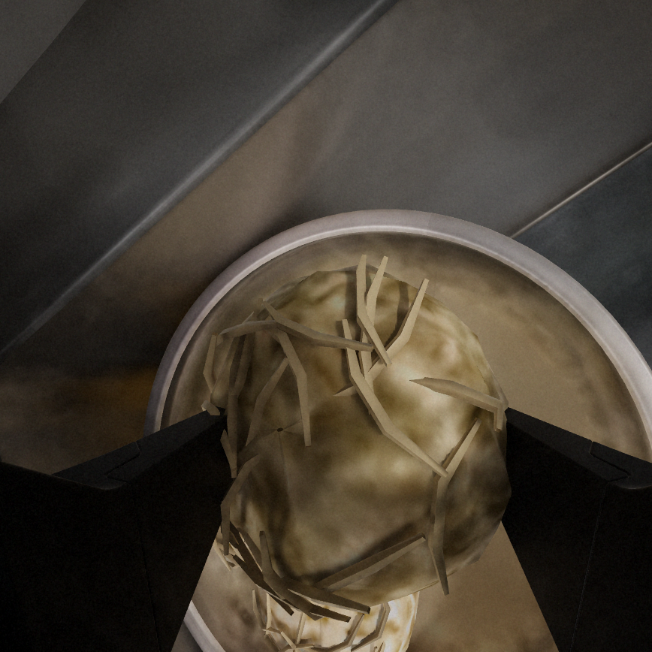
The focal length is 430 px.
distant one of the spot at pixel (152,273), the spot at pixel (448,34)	spot at pixel (152,273)
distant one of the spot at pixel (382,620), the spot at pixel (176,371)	spot at pixel (176,371)
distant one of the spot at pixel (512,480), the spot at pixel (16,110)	spot at pixel (16,110)
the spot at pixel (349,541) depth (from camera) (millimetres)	81
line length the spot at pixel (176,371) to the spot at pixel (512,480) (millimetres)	182
